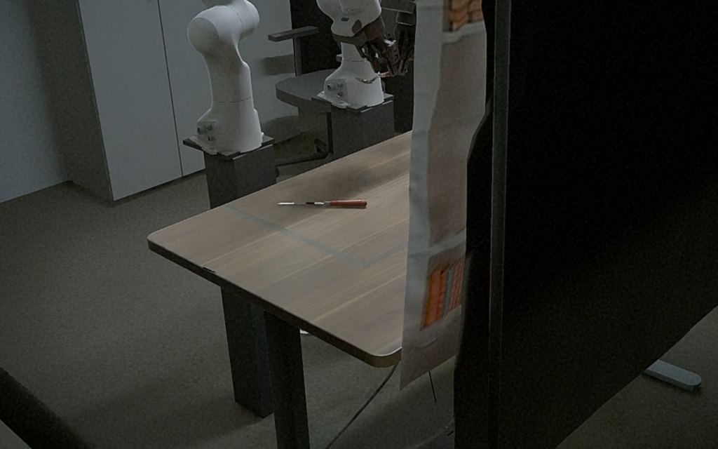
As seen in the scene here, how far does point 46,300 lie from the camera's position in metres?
3.547

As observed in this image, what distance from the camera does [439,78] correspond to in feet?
4.465

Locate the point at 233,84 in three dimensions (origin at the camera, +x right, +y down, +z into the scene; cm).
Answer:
(-33.3, -37.2, 238.2)

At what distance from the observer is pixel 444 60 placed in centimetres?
135.0

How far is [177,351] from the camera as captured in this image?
3168 mm

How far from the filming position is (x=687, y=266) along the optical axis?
91.36 inches

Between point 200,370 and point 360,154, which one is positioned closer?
point 360,154

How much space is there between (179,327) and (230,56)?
132.1 centimetres

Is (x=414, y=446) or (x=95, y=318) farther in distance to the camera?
(x=95, y=318)

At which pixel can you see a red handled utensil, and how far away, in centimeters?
(355,203), 209.0 centimeters

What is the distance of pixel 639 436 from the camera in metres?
2.642

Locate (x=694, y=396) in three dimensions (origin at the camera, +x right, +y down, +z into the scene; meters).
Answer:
(1.050, 0.539, 2.802)

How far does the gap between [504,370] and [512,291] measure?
0.184 meters

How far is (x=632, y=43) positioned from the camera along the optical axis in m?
1.787

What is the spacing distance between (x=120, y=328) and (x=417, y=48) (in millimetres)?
2319

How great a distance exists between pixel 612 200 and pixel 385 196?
530 mm

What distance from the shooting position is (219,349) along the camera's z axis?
3.169m
